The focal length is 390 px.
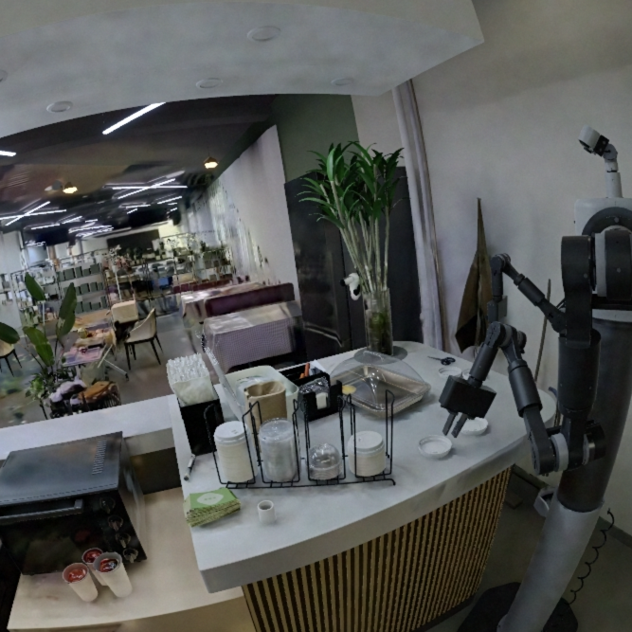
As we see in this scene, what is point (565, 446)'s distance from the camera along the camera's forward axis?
0.642m

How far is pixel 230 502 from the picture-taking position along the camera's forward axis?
2.613 ft

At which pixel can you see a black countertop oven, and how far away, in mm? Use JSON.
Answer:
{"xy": [62, 503], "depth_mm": 810}

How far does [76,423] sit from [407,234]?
7.725 feet

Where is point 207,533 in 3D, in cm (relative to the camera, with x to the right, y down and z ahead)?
(-22.6, 48.7, 74.5)

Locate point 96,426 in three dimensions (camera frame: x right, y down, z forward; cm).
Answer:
(-82.9, 42.9, 127.0)

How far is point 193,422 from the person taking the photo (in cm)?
104.6

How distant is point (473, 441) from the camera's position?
99.9cm

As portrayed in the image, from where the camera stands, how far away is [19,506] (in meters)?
0.756

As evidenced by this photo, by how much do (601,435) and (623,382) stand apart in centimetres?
24.3

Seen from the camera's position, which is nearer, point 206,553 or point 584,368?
point 584,368

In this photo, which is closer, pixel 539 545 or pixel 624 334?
pixel 624 334

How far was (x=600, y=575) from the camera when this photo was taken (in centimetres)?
126.2

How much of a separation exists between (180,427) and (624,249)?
1317 millimetres

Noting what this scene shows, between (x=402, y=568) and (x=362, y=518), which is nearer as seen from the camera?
(x=362, y=518)

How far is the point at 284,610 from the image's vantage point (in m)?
0.894

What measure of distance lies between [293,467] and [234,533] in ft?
0.713

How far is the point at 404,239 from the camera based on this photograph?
268.0cm
